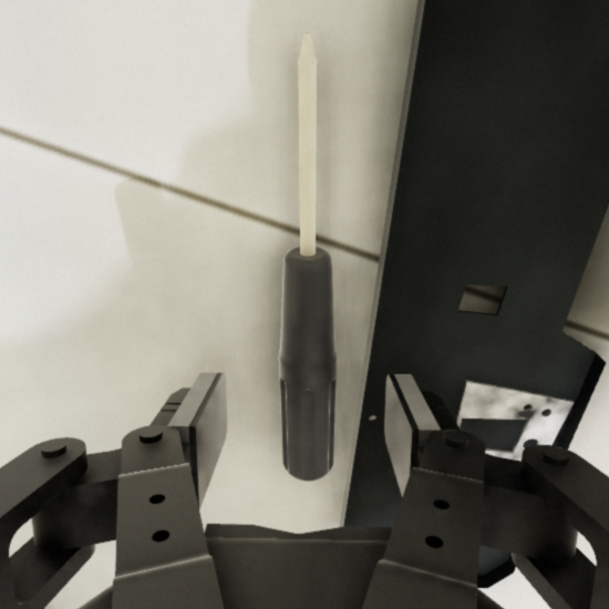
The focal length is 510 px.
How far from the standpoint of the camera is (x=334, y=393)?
0.525 ft

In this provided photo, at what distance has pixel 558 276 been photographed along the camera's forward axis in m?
0.155

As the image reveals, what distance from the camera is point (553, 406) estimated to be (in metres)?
0.180

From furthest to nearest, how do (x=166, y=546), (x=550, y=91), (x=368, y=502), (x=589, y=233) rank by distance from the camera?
(x=368, y=502)
(x=589, y=233)
(x=550, y=91)
(x=166, y=546)

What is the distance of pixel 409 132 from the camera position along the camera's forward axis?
0.131 metres

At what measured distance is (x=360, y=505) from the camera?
0.203 meters

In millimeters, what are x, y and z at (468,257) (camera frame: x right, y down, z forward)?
(49, -14, 150)

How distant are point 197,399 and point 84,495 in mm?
36

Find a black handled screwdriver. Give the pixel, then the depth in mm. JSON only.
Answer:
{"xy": [315, 330], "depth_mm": 143}

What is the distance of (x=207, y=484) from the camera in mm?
131

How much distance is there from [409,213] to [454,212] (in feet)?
0.042

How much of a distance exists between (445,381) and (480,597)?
10.6 centimetres

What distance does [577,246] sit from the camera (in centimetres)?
15.0

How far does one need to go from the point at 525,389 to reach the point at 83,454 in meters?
0.142

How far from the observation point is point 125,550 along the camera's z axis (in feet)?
0.230

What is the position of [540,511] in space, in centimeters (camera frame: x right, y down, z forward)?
(4.6, 4.0, 10.0)

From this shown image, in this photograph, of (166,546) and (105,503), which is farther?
(105,503)

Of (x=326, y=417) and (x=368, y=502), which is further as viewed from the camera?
(x=368, y=502)
